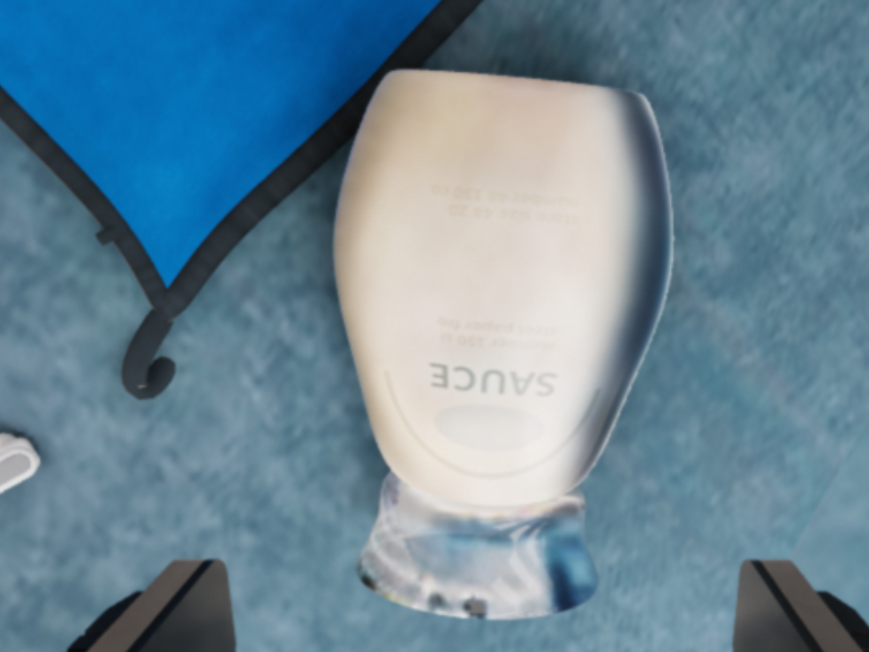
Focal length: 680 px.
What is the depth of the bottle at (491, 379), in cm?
18.6
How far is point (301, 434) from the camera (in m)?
0.236
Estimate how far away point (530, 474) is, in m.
0.192
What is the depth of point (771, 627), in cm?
10.0
